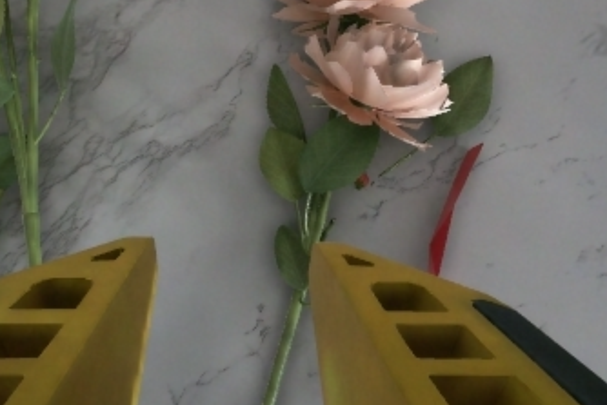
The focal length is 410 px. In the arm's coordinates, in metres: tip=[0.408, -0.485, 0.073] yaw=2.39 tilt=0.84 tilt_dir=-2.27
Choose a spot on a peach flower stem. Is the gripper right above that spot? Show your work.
Peach flower stem: pixel (362, 97)
Where the gripper would land: (246, 263)
Offset right in the picture: about 0.049 m
Offset up in the picture: about 0.068 m
Picture right, in the arm's axes = (cos(yaw), sin(yaw)) = (cos(2.39), sin(2.39)) = (-0.731, 0.683)
Picture up, in the arm's axes = (-sin(yaw), cos(yaw)) = (-0.683, -0.731)
Move = offset right * picture right + offset up * picture up = 0.049 * (-0.731, 0.683) + 0.068 * (-0.683, -0.731) = (-0.082, -0.016) m
Goal = tip + move = (0.408, -0.485) + (-0.082, -0.016) = (0.326, -0.501) m
Distance to move = sqrt((-0.082)^2 + (-0.016)^2) = 0.084 m
Lined up (within 0.02 m)? 0.084 >= 0.02, so no
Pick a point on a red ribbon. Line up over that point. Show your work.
Red ribbon: pixel (469, 160)
Where the gripper would land: (246, 263)
Offset right in the picture: about 0.109 m
Offset up in the picture: about 0.049 m
Picture right, in the arm's axes = (cos(yaw), sin(yaw)) = (cos(2.39), sin(2.39)) = (-0.731, 0.683)
Picture up, in the arm's axes = (-sin(yaw), cos(yaw)) = (-0.683, -0.731)
Move = offset right * picture right + offset up * picture up = 0.109 * (-0.731, 0.683) + 0.049 * (-0.683, -0.731) = (-0.113, 0.039) m
Goal = tip + move = (0.408, -0.485) + (-0.113, 0.039) = (0.295, -0.446) m
Distance to move = sqrt((-0.113)^2 + 0.039^2) = 0.120 m
Lined up before the move (within 0.02 m)? 0.120 >= 0.02, so no
